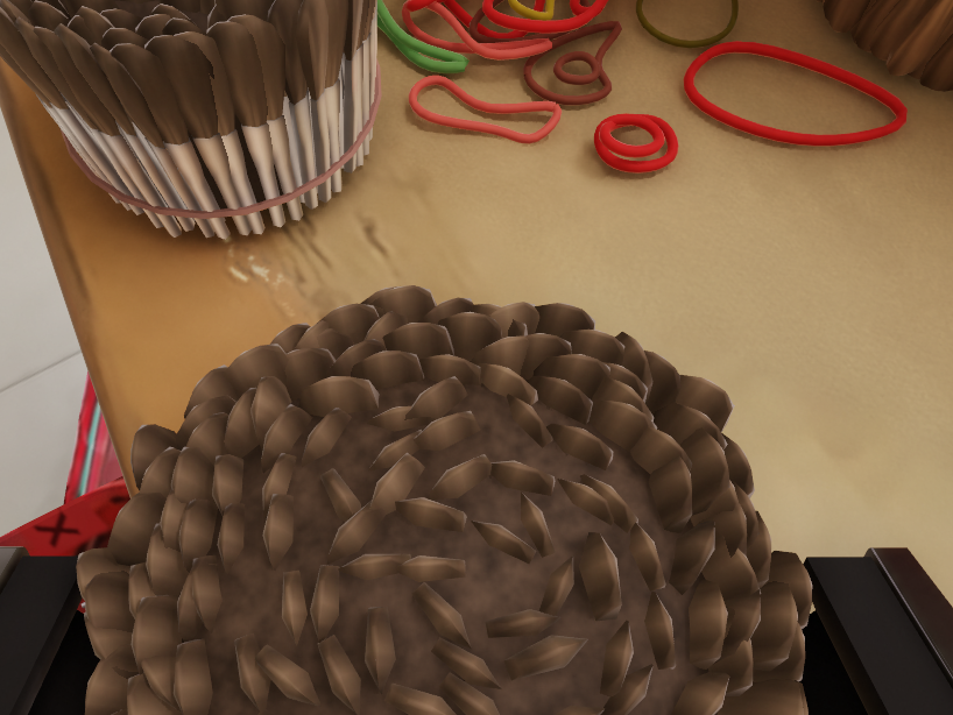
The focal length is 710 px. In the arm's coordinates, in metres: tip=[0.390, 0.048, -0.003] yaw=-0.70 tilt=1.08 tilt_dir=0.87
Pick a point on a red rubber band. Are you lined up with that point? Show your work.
Red rubber band: at (877, 90)
Spot straight below the gripper: (442, 563)
Offset right in the image ≈ 0.099 m
Offset up in the image ≈ 0.108 m
Image right, in the arm's axes = (cos(yaw), sin(yaw)) = (cos(-0.70), sin(-0.70)) = (0.765, -0.644)
Image up, in the arm's axes = (-sin(yaw), cos(yaw)) = (0.644, 0.765)
Move = offset right × image right + offset up × image up = 0.099 × (0.765, -0.644) + 0.108 × (0.644, 0.765) = (0.145, 0.019) m
New position = tip + move = (0.390, 0.048) + (0.145, 0.019) = (0.535, 0.067) m
Length of the move = √(0.145² + 0.019²) = 0.146 m
Lined up (within 0.02 m)? 0.146 ≥ 0.02, so no
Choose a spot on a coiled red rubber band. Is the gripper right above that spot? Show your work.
Coiled red rubber band: at (649, 122)
Spot straight below the gripper: (442, 563)
Offset right in the image ≈ 0.044 m
Offset up in the image ≈ 0.094 m
Image right, in the arm's axes = (cos(yaw), sin(yaw)) = (cos(-0.70), sin(-0.70)) = (0.765, -0.644)
Image up, in the arm's axes = (-sin(yaw), cos(yaw)) = (0.644, 0.765)
Move = offset right × image right + offset up × image up = 0.044 × (0.765, -0.644) + 0.094 × (0.644, 0.765) = (0.094, 0.044) m
New position = tip + move = (0.390, 0.048) + (0.094, 0.044) = (0.484, 0.092) m
Length of the move = √(0.094² + 0.044²) = 0.104 m
Lined up (within 0.02 m)? 0.104 ≥ 0.02, so no
